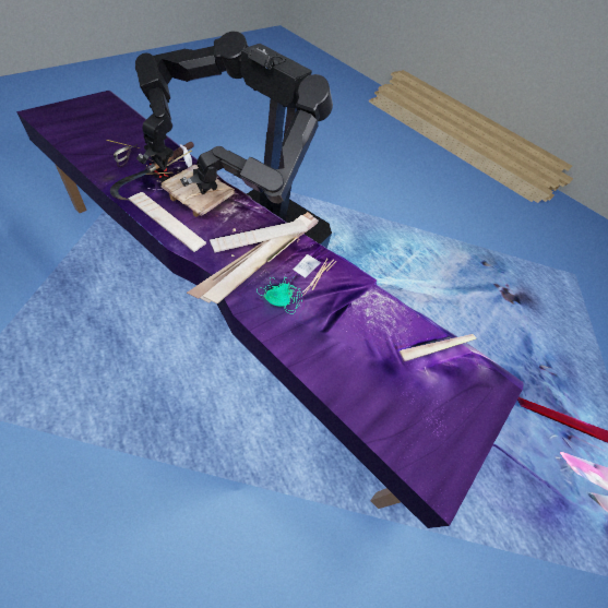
The long flat strip near (195, 290) is at a depth of 4.6 ft.
As the crow flies, the pale wooden board near (148, 203) to the long flat strip near (195, 290) is 1.8 ft.
Measured in 3D, the distance from point (296, 168) to point (153, 58) is 2.4 ft.
The camera's distance to the pale wooden board near (148, 203) comes out to 5.3 ft.
Point (205, 287) is at a depth of 4.6 ft.
The 3D distance between point (167, 130) and point (147, 145) comes to 0.4 ft.
